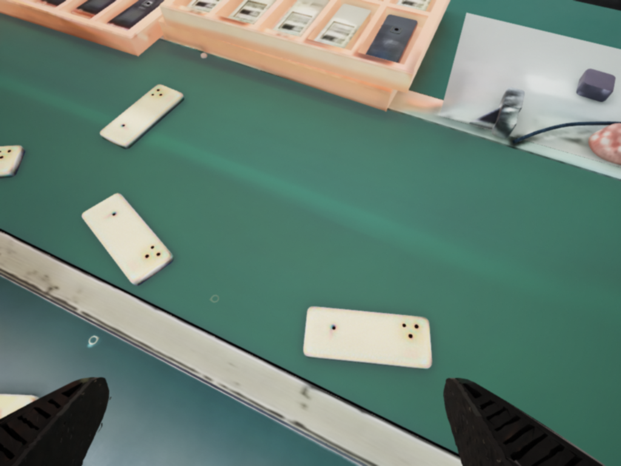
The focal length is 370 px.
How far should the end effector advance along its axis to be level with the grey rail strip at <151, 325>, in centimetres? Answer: 19.2 centimetres
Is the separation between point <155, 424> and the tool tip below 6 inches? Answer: No
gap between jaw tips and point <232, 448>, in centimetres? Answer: 25.2 centimetres
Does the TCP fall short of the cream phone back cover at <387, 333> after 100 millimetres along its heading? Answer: Yes
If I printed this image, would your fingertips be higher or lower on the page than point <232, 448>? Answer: Higher
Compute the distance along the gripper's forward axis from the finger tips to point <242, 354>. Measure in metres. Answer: 0.168 metres
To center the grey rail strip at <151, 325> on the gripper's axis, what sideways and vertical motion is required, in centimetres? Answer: 14.9 centimetres to the left, then 17.0 centimetres down
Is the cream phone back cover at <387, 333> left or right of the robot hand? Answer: Right
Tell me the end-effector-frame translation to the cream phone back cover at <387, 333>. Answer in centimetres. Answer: 8.5 centimetres to the right, then 17.1 centimetres down, then 18.2 centimetres forward
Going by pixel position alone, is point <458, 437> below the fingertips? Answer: Yes
